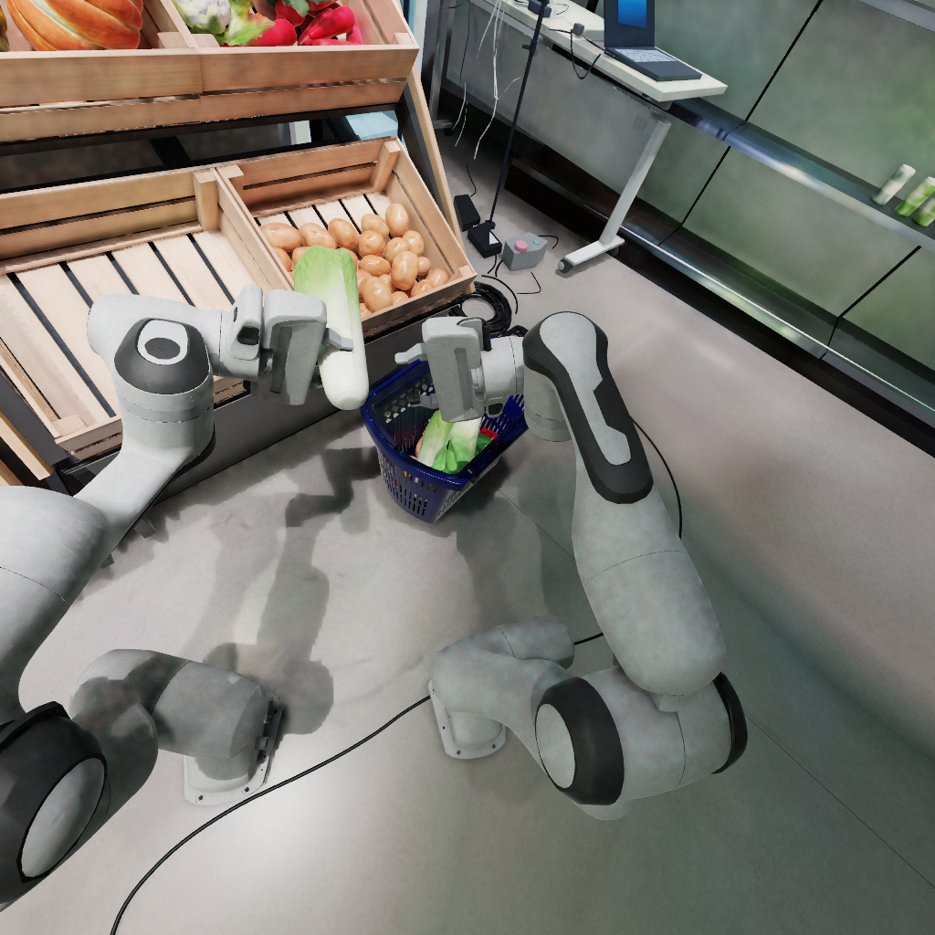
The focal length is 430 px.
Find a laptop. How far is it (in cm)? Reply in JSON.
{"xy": [627, 27], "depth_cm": 151.4}
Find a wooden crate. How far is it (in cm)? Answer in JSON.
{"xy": [122, 237], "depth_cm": 81.4}
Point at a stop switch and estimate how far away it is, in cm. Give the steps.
Position in the image: (528, 246)
Edges: (502, 260), (547, 243)
Apparent span = √((547 - 502)² + (260 - 243)²) = 48 px
Real span ≈ 22.7 cm
Depth = focal length × real span / apparent span = 430 × 22.7 / 48 = 203.4 cm
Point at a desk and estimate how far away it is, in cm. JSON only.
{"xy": [583, 120], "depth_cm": 188.2}
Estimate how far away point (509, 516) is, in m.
1.28
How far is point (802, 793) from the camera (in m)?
1.03
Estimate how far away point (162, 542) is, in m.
1.05
